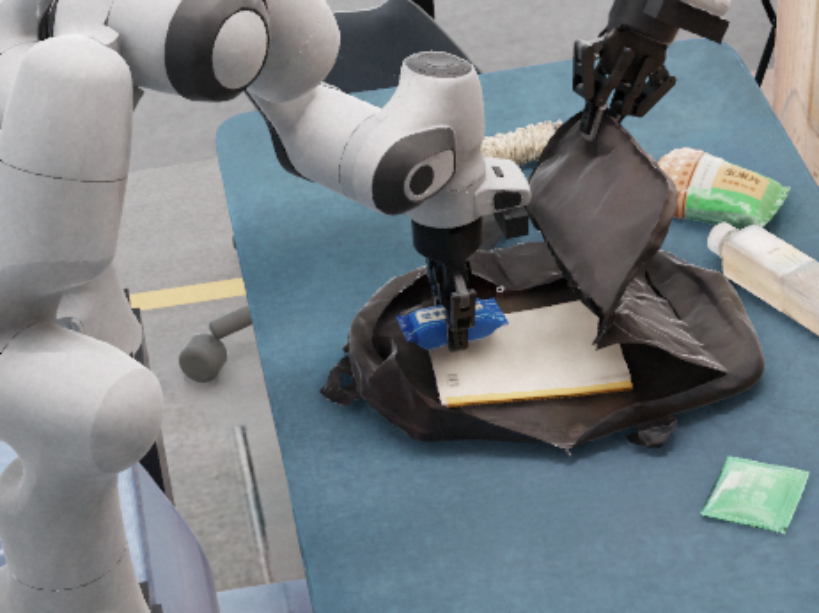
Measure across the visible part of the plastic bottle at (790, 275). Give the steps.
Real span ≈ 6.9 cm
Opposite edges: (772, 306), (804, 253)
Span in the image = √((804 - 772)² + (306 - 253)²) = 62 px
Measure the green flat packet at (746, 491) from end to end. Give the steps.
Real span ≈ 8.6 cm
Opposite edges: (714, 484), (797, 503)
Span in the image = √((797 - 714)² + (503 - 484)²) = 85 px
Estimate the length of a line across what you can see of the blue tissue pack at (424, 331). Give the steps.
Real span ≈ 4.5 cm
Opposite edges: (419, 310), (429, 348)
Span in the image = √((429 - 419)² + (348 - 310)²) = 39 px
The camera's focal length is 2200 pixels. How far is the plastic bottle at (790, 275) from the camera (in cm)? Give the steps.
Distance = focal length · real span / span in the image = 2200 · 6.9 / 62 = 244.8 cm
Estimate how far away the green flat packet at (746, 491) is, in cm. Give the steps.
Distance = focal length · real span / span in the image = 2200 · 8.6 / 85 = 222.6 cm
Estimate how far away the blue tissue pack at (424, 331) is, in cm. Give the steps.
Distance = focal length · real span / span in the image = 2200 · 4.5 / 39 = 253.8 cm
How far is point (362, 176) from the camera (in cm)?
216.9
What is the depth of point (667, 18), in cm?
223.9
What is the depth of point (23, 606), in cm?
197.8
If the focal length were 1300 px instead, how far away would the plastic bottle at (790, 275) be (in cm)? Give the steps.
Distance = focal length · real span / span in the image = 1300 · 6.9 / 62 = 144.7 cm
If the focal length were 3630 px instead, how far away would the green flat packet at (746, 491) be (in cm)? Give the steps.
Distance = focal length · real span / span in the image = 3630 · 8.6 / 85 = 367.3 cm
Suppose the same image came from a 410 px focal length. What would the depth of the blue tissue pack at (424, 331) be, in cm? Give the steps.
Distance = focal length · real span / span in the image = 410 · 4.5 / 39 = 47.3 cm
